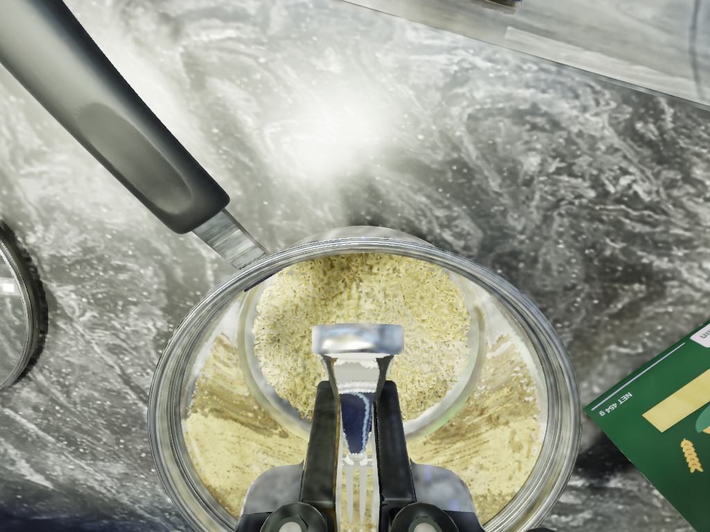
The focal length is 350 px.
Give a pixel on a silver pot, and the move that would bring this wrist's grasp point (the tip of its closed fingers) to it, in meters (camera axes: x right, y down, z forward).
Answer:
(220, 382), offset (-0.075, 0.023, 0.088)

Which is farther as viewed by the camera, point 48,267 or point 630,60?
point 630,60

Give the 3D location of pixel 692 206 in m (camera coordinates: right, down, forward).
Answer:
(0.207, -0.036, 0.214)

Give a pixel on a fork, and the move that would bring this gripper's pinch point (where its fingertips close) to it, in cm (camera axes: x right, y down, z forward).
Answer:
[358, 383], offset (0.0, -1.4, -2.3)

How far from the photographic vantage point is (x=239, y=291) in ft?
0.439

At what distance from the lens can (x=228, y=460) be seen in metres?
0.183

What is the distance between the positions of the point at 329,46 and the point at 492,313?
0.560 feet

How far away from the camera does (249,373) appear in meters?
0.229

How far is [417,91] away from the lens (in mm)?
197

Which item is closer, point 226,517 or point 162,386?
point 162,386

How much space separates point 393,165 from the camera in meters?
0.209

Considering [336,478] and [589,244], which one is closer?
[336,478]

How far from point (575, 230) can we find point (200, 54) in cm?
24.4

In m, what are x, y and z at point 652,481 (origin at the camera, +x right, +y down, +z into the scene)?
(0.166, 0.121, 0.195)

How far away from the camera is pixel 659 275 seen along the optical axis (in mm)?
226

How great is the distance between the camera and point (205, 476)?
165 mm

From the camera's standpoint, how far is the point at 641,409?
22.5cm

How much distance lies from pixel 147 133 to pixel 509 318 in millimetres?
153

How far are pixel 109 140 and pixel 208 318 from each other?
0.068m
